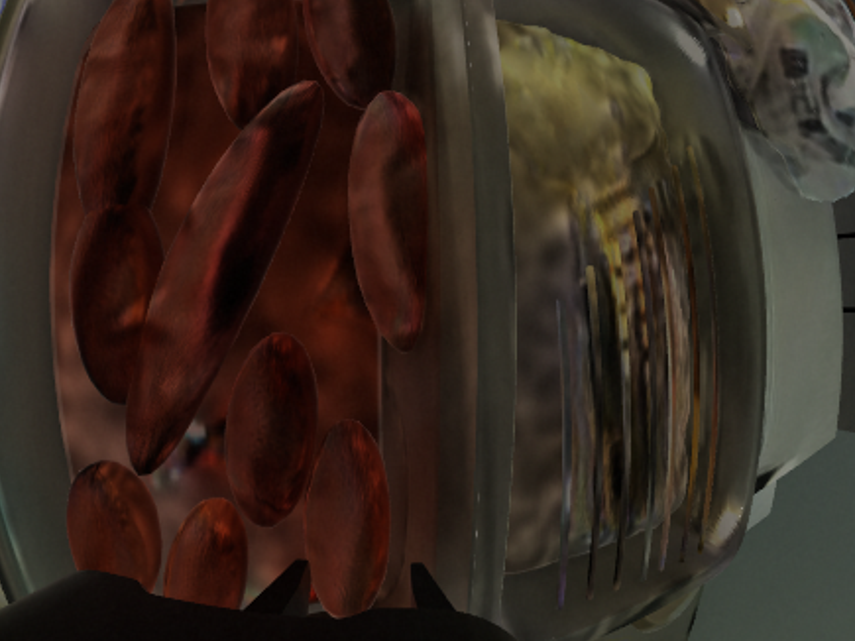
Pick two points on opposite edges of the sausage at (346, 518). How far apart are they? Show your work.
Real size ≈ 3.0 cm
Edge pixels: (302, 518), (391, 518)
Size in pixels = 391 - 302 = 89 px
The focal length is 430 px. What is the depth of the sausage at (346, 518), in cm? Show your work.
Distance = focal length · real size / size in pixels = 430 · 3.0 / 89 = 14.5 cm
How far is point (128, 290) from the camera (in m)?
0.112
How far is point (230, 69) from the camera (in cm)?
11.3
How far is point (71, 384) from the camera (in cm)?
13.1
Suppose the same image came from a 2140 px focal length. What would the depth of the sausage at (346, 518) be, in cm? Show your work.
Distance = focal length · real size / size in pixels = 2140 · 3.0 / 89 = 72.1 cm
